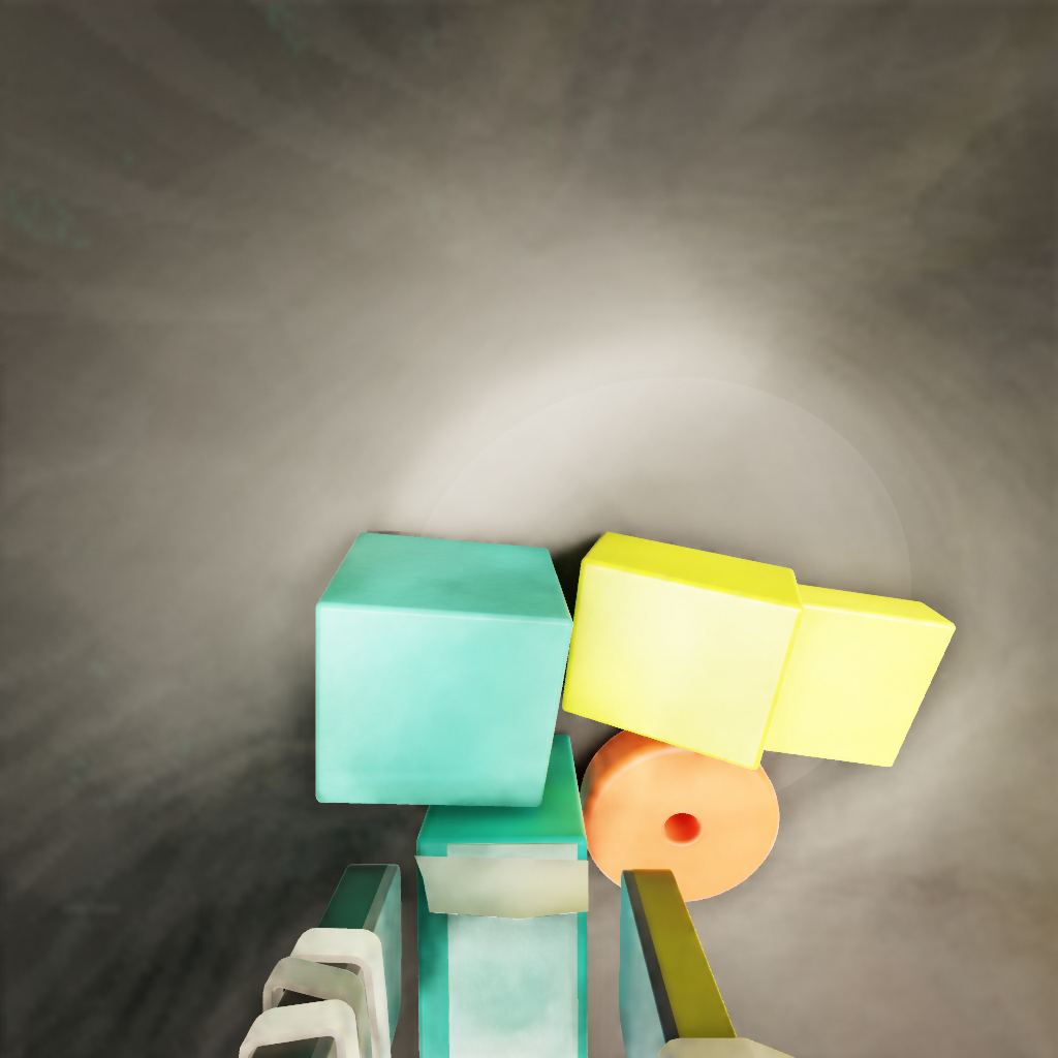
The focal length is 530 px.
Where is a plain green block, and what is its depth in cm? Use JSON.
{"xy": [457, 720], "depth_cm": 7.0}
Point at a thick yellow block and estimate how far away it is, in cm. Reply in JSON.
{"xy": [719, 656], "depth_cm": 7.3}
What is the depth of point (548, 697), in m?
0.070
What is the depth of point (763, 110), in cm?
5.3
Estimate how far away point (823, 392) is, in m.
0.082
